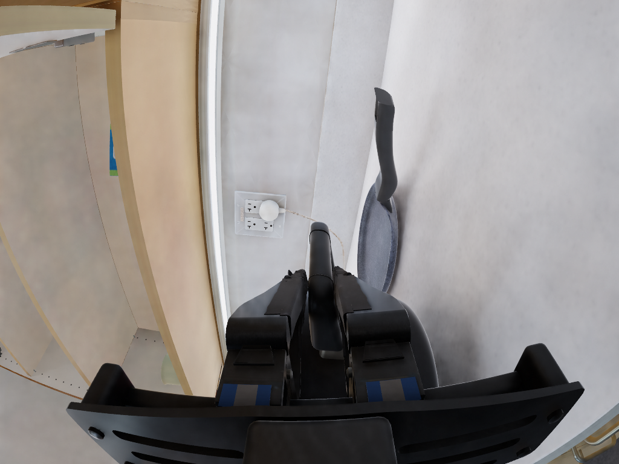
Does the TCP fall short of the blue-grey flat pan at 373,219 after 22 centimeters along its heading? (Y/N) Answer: Y
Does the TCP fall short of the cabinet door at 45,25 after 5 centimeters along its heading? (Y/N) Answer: N
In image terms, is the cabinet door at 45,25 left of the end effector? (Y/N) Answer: Y
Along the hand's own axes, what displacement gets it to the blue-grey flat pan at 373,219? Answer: 10.1 centimeters right, 12.9 centimeters down, 35.2 centimeters forward
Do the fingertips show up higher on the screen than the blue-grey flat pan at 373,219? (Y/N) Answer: N
